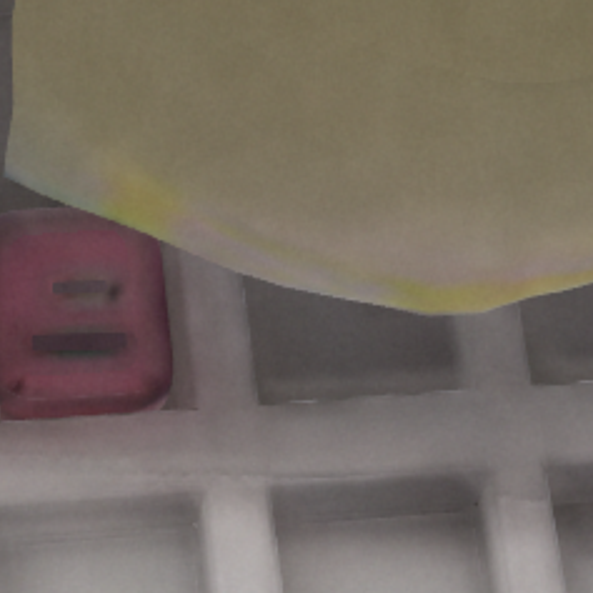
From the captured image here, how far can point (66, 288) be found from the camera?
788mm

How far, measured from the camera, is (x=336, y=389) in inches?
31.57

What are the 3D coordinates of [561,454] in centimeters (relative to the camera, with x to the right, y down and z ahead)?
(5.8, 3.4, 77.7)

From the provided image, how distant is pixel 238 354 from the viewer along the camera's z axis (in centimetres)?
78.1

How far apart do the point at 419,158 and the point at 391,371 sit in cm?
24.5

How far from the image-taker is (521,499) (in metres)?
0.772

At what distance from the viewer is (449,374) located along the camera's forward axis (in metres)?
0.806

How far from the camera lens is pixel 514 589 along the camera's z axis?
0.764 meters

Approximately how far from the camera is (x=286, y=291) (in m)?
0.811

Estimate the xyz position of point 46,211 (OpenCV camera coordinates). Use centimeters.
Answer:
(-5.6, -1.9, 79.8)

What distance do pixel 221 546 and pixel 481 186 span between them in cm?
21.0

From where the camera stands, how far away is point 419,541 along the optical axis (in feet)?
2.587

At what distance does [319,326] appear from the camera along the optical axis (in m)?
0.808

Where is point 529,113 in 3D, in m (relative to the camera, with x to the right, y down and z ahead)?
(0.036, -0.028, 0.551)

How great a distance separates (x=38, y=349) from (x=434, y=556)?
9.9 centimetres

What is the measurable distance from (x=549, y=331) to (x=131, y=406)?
10.0 cm
